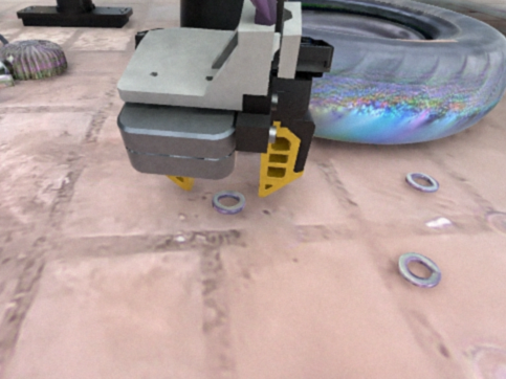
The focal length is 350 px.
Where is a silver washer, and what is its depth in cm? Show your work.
Location: (234, 195)
Edges: (211, 202), (244, 202)
Size in pixels = 244 - 211 = 33 px
True size ≈ 2.3 cm
Depth = focal length · true size / size in pixels = 350 · 2.3 / 33 = 24.4 cm
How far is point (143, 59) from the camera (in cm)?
12.9
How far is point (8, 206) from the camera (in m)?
0.236
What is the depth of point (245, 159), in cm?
28.9
